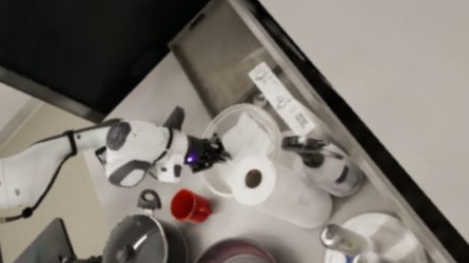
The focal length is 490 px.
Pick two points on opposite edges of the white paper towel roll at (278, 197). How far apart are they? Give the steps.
Actual size ≈ 10.6 cm
Edges: (270, 215), (292, 171)
Size in pixels = sqrt((292 - 270)^2 + (215 - 171)^2) = 49 px
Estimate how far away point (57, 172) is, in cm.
114.7
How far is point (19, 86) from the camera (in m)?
1.627
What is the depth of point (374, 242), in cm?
108.4
